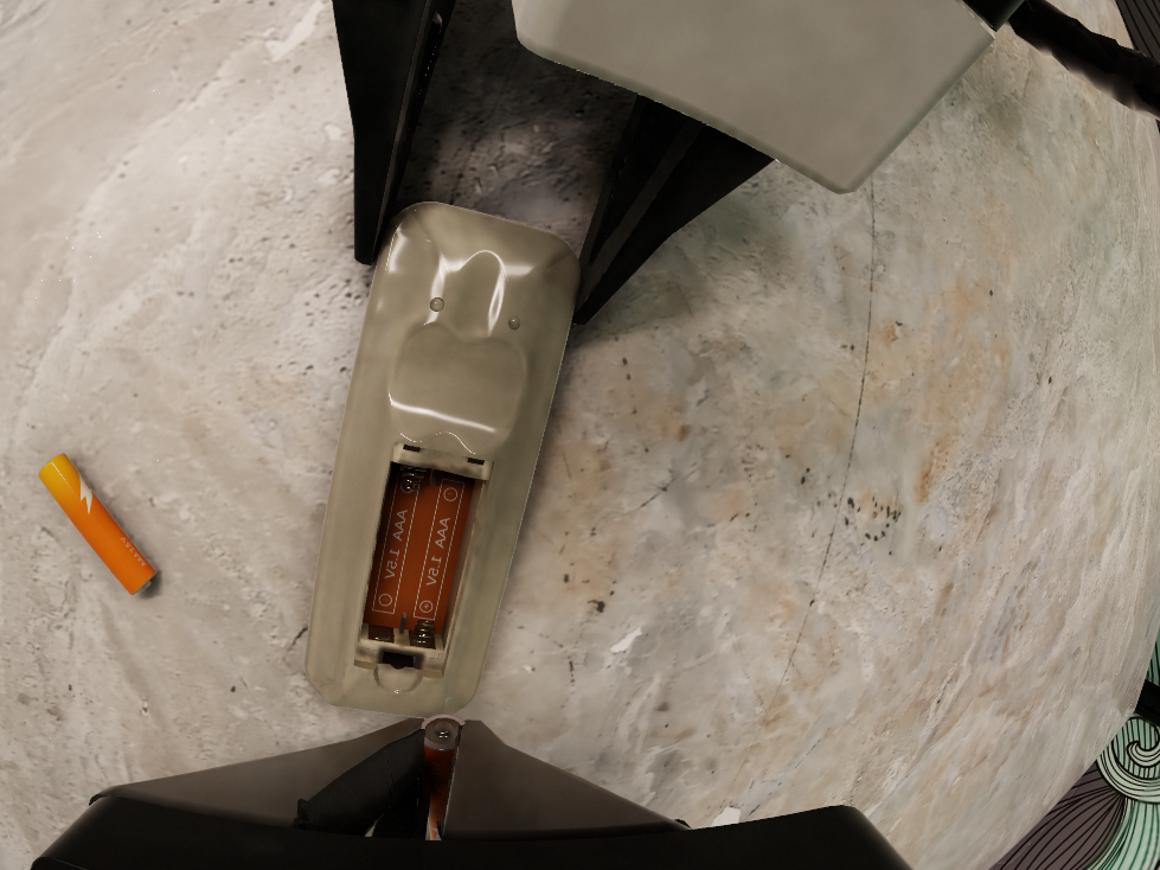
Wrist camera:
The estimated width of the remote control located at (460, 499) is 2 inches.
